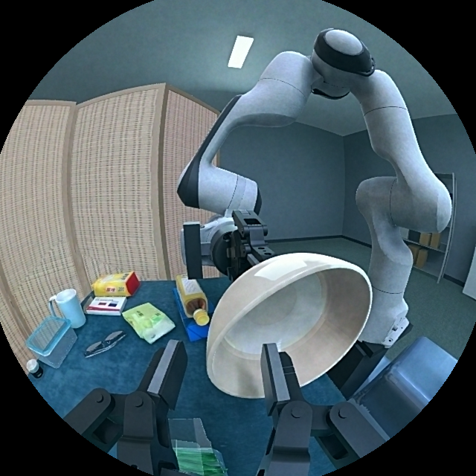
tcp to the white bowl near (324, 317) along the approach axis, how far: 4.6 centimetres.
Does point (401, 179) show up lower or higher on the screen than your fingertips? Higher.
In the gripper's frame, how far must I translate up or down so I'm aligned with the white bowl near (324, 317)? 1.4 centimetres down.
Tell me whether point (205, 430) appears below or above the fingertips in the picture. Below.
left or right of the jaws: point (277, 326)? Right.
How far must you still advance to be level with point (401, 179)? 16.3 centimetres.
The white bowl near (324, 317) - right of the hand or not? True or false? True.
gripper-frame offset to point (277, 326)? 4.3 centimetres right, 2.6 centimetres down, 5.4 centimetres forward.
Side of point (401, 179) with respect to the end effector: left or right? Right.
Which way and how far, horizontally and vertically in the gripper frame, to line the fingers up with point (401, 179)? 31.0 centimetres right, 13.9 centimetres up.
